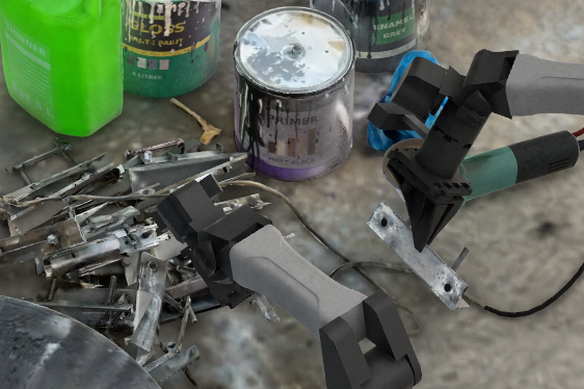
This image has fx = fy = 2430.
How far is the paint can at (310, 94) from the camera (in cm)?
334.9
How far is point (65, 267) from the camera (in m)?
3.26
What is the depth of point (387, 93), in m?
3.47
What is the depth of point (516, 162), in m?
3.37
